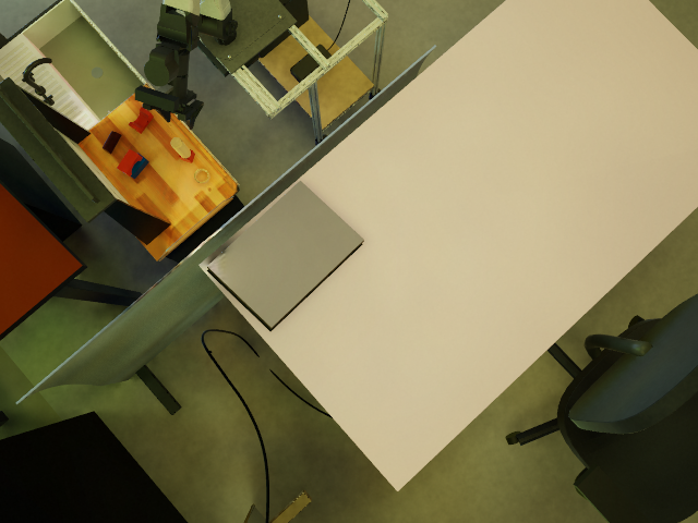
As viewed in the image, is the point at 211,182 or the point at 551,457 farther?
the point at 551,457

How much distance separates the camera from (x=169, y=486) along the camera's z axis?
2.042m

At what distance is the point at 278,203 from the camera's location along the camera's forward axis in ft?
4.701

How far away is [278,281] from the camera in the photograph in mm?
1410

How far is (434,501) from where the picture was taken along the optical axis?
2043 mm

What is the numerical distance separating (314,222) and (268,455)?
39.49 inches

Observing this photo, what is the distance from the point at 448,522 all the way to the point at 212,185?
4.478 feet

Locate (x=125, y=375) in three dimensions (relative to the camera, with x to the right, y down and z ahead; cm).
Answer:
(-73.6, 37.5, 199.1)

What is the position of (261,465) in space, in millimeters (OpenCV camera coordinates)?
(-300, 697, 2053)

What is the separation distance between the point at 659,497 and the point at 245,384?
1.300m

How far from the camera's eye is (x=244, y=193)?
85.30 inches

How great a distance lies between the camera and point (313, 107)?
1792mm

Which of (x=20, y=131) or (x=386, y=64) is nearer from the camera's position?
(x=20, y=131)

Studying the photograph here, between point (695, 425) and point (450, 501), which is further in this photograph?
point (450, 501)

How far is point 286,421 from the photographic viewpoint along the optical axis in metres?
2.071

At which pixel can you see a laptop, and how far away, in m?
(296, 238), 1.423 m

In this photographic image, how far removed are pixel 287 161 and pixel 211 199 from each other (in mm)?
619

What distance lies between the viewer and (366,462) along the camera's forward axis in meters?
2.057
